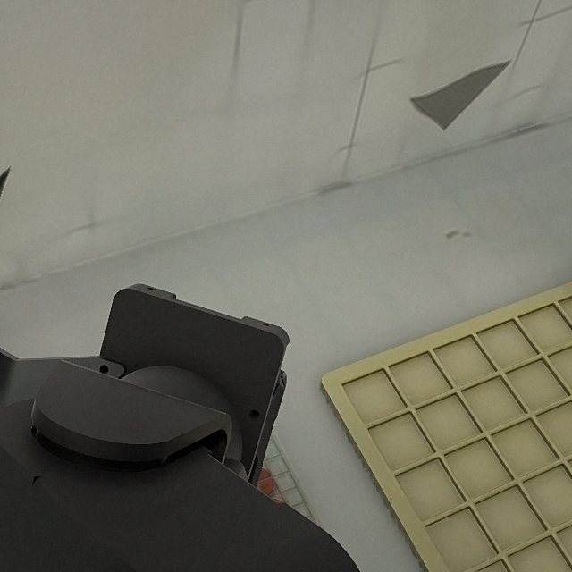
Tell me the distance between the camera and the spot at (551, 351). Report lengths in mm. Tell me briefly. -> It's 470 mm away.
Camera distance of the spot at (12, 467), in mm? Tell me briefly. -> Around 203 mm.
What's the distance to the spot at (541, 505) from the camera position, in mm? Tell me briefly. -> It's about 418 mm away.
Is the spot at (74, 427) or is the spot at (91, 559) the farther one from the camera? Tell me briefly. -> The spot at (74, 427) lies farther out.
Judge whether the spot at (155, 436) lies more than 90 mm away from the camera. (yes/no) -> Yes
Are the camera and the spot at (284, 556) more than 86 mm apart? (yes/no) -> Yes
how far away is the spot at (284, 556) from the spot at (155, 436)
Report lengths in mm. Tell me briefly. -> I'd say 47 mm.
